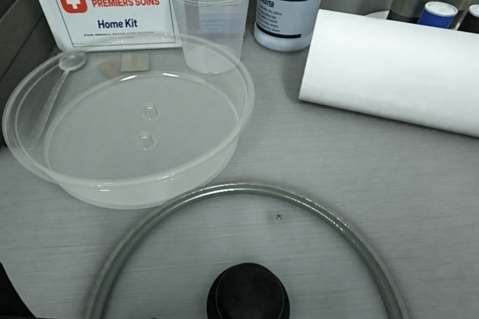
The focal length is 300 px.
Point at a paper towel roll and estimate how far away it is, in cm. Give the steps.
Position in the image: (455, 63)
Opposite edges: (405, 121), (425, 25)
Size in pixels = √((425 - 405)² + (121 - 25)²) = 98 px
Actual size ≈ 11.0 cm
Depth = focal length × actual size / size in pixels = 300 × 11.0 / 98 = 33.7 cm
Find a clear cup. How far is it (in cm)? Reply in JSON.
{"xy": [210, 1], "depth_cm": 46.6}
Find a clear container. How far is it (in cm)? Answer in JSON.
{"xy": [97, 105], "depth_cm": 40.2}
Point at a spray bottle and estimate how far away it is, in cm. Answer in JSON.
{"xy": [295, 7], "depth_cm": 44.5}
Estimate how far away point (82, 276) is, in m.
0.26
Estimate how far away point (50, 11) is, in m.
0.44
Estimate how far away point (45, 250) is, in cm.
27.3
